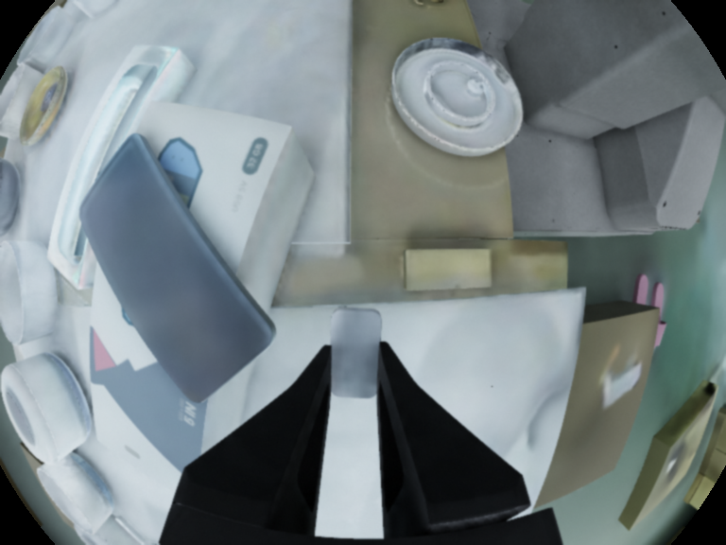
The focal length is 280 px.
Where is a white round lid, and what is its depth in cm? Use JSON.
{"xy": [438, 94], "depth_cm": 22.5}
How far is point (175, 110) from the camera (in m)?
0.12
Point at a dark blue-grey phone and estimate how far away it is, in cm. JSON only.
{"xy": [125, 205], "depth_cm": 11.7}
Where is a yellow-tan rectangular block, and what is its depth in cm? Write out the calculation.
Pixel: (421, 263)
Edges: (447, 248), (448, 288)
Size in pixels = sqrt((448 - 447)^2 + (288 - 248)^2) = 40 px
Real size: about 3.3 cm
Depth = focal length * real size / size in pixels = 280 * 3.3 / 40 = 23.1 cm
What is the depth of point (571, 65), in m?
0.21
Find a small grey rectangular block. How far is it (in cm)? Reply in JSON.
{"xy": [363, 332], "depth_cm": 10.6}
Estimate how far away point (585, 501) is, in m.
0.70
